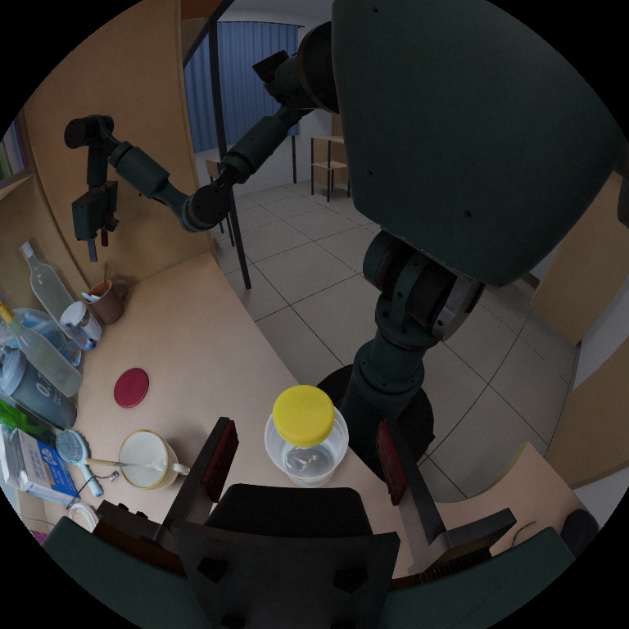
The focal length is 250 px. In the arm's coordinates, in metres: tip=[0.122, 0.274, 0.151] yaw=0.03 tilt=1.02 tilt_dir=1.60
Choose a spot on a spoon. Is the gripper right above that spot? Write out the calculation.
Spoon: at (156, 465)
Where the gripper would land: (309, 456)
Gap right in the image ≈ -0.239 m
Gap up in the image ≈ -0.012 m
Image right, in the arm's axes = (cos(yaw), sin(yaw)) = (cos(0.03), sin(0.03)) = (1.000, 0.030)
Image up, in the arm's axes = (-sin(yaw), cos(yaw)) = (-0.030, 1.000)
Move = gap right × image right + gap up × image up = -0.239 × (1.000, 0.030) + (-0.012) × (-0.030, 1.000) = (-0.239, -0.019) m
Goal = tip + move = (0.122, 0.274) + (-0.239, -0.019) = (-0.117, 0.255) m
Distance to move = √((-0.239)² + (-0.019)²) = 0.240 m
Lined up (within 0.02 m)? 0.240 ≥ 0.02, so no
